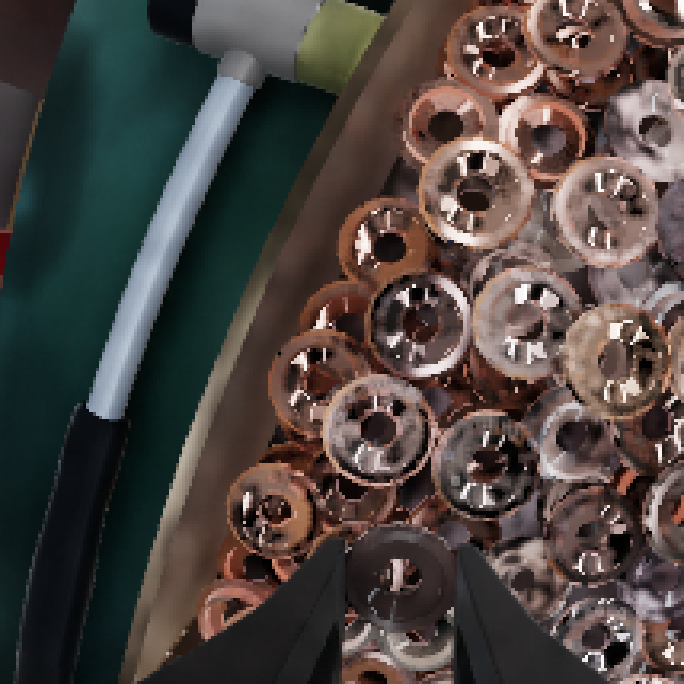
How far off is the metallic eyelet near 647,353 from whoever took this picture? 4.1 inches.
Give the depth of the spot at pixel 129,30 relative to the camera. 7.2 inches.
the camera and the small round fitting near 372,548 more than 7 inches apart? Nope.
Length of the straight line joining the metallic eyelet near 647,353 and the small round fitting near 372,548? 2.4 inches.
Give me the depth of the hammer near 196,11. 6.1 inches.
